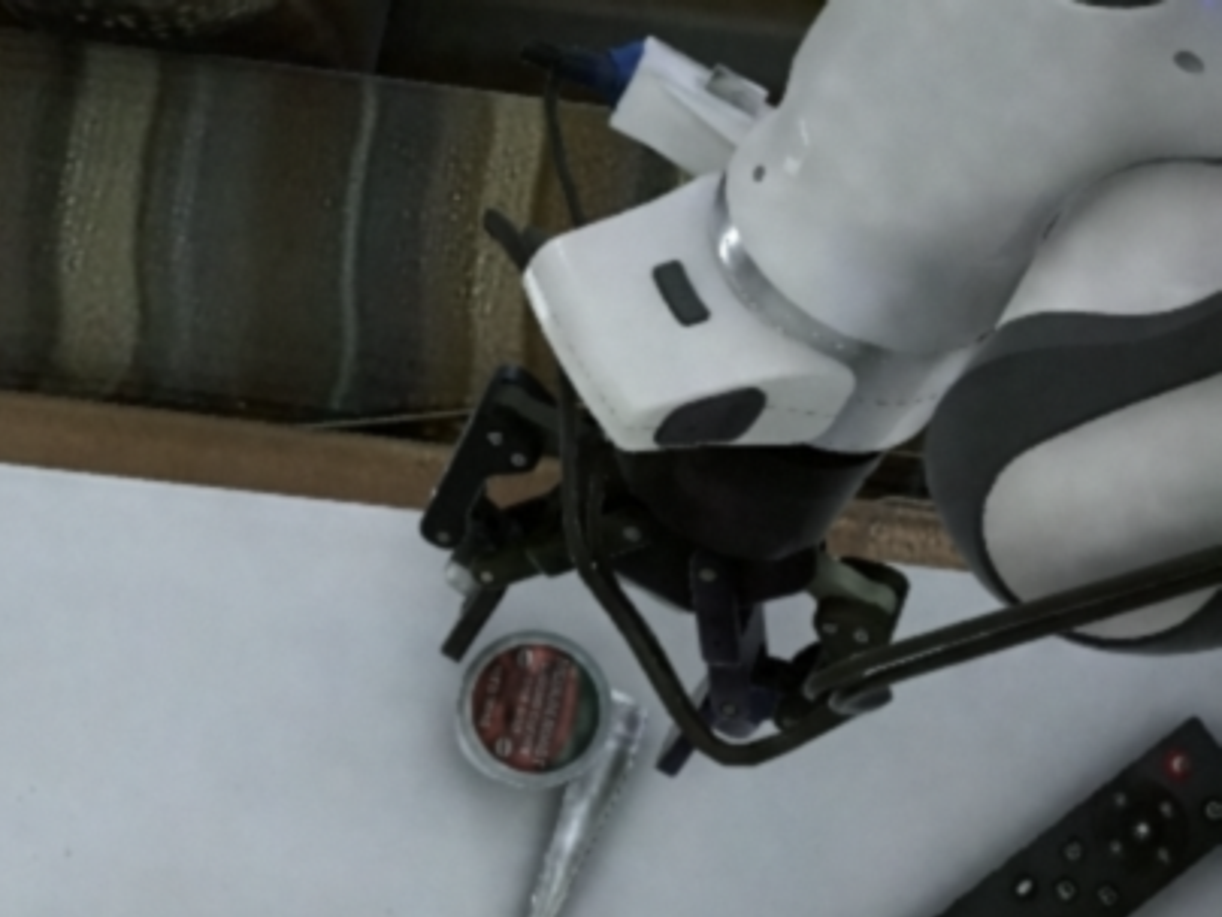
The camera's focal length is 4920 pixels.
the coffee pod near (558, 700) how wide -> 0.05 m
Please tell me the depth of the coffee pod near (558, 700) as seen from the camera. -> 1.54 m
